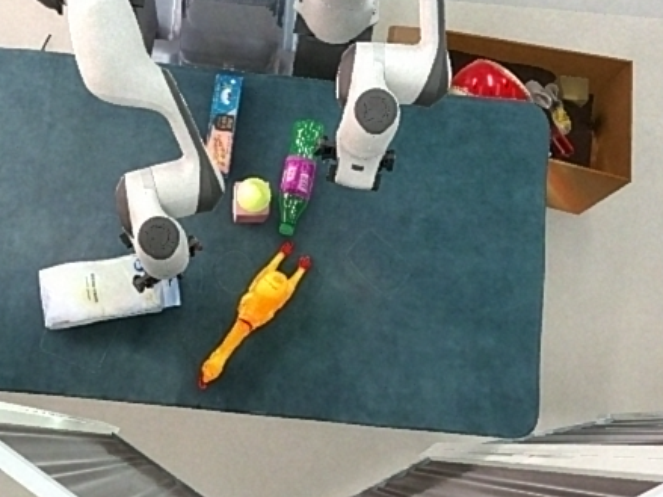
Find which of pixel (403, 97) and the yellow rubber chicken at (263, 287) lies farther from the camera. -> yellow rubber chicken at (263, 287)
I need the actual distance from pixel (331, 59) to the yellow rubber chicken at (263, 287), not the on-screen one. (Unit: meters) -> 0.59
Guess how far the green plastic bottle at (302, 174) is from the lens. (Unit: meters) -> 2.16
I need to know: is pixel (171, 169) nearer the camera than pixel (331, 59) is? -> Yes.
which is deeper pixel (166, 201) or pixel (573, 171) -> pixel (573, 171)
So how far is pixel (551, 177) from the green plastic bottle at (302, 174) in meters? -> 0.88
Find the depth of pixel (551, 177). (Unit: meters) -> 2.77
